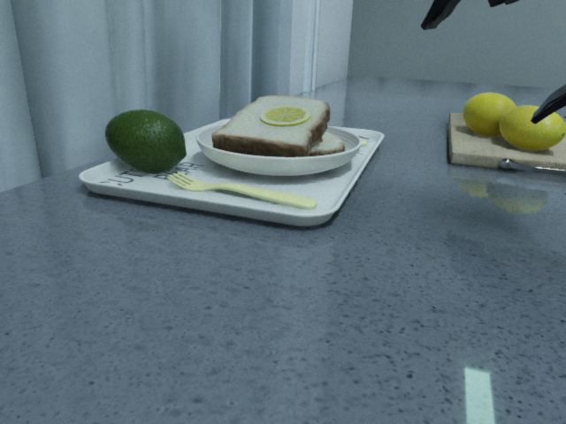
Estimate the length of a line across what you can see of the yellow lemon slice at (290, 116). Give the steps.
Physical span: about 5.8 cm
Edges: (259, 116), (310, 116)
Apparent span = 310 - 259 = 51 px
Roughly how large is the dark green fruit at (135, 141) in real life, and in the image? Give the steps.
Physical span: about 8.0 cm
Edges: (107, 141), (184, 141)
Apparent span = 184 - 107 = 77 px
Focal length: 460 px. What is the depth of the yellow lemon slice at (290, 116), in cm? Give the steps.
Depth = focal length * physical span / apparent span = 460 * 5.8 / 51 = 52.3 cm
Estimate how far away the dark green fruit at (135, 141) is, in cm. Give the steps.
Depth = focal length * physical span / apparent span = 460 * 8.0 / 77 = 47.8 cm
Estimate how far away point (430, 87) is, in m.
1.429
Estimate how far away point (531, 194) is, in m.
0.486
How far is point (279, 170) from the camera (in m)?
0.471
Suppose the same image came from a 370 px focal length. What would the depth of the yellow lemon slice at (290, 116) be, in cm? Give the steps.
Depth = focal length * physical span / apparent span = 370 * 5.8 / 51 = 42.1 cm
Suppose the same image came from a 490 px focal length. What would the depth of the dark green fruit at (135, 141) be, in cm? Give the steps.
Depth = focal length * physical span / apparent span = 490 * 8.0 / 77 = 50.9 cm
